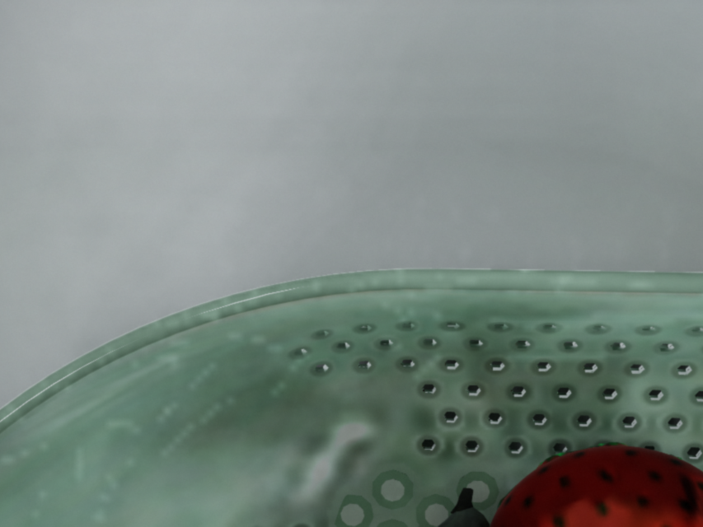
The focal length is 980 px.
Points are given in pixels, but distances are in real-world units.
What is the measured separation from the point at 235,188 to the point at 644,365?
0.10 m

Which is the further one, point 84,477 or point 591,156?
point 591,156

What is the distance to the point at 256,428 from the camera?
7.91 inches

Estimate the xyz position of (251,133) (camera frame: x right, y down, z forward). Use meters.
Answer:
(-0.022, -0.029, 0.217)

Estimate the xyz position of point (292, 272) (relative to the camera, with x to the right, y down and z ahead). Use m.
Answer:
(-0.013, 0.002, 0.217)

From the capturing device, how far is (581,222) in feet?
0.69

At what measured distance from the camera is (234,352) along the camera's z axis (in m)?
0.18

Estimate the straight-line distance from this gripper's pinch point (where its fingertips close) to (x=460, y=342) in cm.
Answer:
4.6

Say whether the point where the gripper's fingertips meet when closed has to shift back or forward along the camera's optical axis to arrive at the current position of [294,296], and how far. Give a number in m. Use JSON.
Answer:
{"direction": "back", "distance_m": 0.066}

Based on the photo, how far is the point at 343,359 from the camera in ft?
0.64

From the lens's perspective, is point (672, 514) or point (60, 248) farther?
point (60, 248)

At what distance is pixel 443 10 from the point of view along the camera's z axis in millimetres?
212

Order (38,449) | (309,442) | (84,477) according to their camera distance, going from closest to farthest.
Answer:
(38,449), (84,477), (309,442)

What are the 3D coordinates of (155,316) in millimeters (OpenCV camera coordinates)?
(-44, 12, 221)

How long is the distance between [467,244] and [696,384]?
0.06 m

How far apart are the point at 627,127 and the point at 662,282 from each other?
0.10 meters

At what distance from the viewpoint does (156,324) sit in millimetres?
120

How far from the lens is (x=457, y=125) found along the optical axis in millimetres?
212

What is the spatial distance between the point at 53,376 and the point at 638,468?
9.6 centimetres

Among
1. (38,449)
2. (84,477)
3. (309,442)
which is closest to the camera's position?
(38,449)

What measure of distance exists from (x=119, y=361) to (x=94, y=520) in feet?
0.25

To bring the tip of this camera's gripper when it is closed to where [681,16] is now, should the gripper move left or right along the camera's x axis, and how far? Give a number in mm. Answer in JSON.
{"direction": "right", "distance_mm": 22}

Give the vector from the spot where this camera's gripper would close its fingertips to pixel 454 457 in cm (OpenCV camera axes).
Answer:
(-2.6, -1.1, 2.4)

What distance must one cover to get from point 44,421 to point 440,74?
0.382 ft

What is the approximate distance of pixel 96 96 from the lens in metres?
0.22

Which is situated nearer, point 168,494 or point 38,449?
point 38,449

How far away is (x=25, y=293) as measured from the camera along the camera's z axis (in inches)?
8.81
